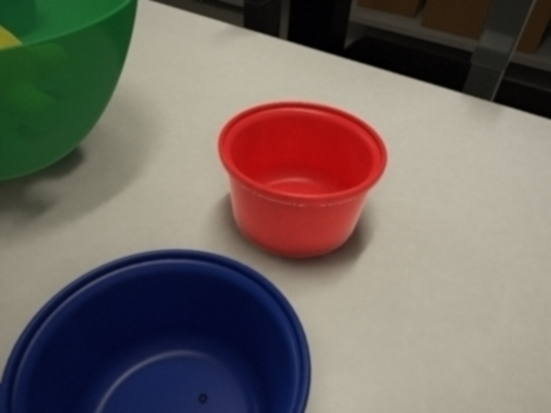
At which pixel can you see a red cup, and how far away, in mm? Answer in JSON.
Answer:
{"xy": [311, 169], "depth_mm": 240}

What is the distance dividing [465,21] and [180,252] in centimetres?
195.1

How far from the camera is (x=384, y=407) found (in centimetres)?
15.7

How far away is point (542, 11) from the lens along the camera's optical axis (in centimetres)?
166.3

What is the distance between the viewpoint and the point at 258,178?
23.6 centimetres

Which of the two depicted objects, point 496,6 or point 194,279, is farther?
point 496,6

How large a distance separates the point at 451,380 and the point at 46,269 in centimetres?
15.8

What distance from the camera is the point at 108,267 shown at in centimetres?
14.4

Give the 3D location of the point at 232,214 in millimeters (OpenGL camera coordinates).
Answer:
(-20, -3, -223)

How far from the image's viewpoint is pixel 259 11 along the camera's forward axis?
379mm

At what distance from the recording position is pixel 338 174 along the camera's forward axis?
0.232 metres

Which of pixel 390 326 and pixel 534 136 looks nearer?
pixel 390 326

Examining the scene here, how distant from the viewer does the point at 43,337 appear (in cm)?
12.8

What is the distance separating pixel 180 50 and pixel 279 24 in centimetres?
10.2

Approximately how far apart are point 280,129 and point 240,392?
0.400 feet

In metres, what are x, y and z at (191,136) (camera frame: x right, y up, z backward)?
(-0.047, 0.039, -0.268)

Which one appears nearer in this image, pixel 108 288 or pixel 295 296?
pixel 108 288

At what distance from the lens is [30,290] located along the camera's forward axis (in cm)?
18.3
